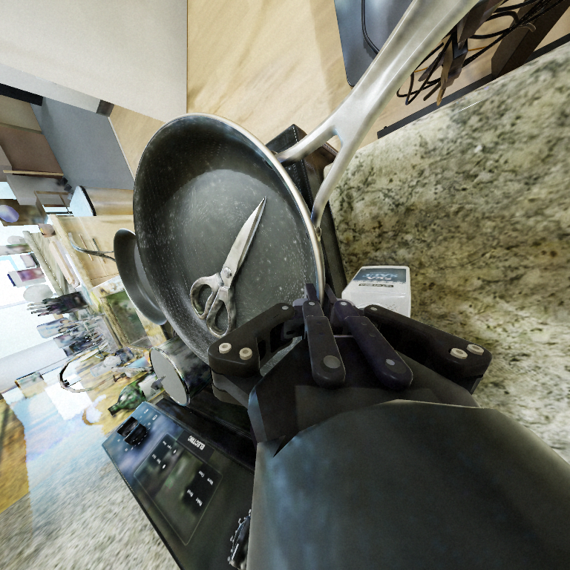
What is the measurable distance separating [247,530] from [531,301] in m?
0.508

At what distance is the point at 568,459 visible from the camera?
0.269 meters

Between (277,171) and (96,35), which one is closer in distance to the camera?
(277,171)

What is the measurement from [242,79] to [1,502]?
7.231ft

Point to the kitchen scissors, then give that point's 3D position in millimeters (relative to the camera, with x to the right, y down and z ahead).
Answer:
[220,279], at (-83, -7, 241)

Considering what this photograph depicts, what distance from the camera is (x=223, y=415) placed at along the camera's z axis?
21.43 inches

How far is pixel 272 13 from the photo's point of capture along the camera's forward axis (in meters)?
1.031

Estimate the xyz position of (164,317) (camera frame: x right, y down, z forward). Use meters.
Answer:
(-0.418, 0.112, 0.647)

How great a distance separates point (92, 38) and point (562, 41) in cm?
205.3

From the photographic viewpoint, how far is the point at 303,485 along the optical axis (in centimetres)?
3.3

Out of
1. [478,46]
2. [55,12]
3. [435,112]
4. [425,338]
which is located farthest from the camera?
[55,12]

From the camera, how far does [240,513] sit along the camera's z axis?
12.49 inches

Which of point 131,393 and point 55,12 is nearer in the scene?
point 131,393

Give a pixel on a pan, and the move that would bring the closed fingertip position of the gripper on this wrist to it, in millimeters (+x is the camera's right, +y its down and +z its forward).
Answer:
[204,168], offset (-116, -135, 34)

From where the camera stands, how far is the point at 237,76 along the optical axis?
123.5 centimetres

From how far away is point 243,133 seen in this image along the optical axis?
12.5 centimetres

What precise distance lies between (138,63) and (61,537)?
2185 millimetres

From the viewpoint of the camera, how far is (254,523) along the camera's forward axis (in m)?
0.040

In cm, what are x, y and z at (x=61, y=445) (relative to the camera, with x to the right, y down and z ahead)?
(-88.3, 63.4, 73.6)
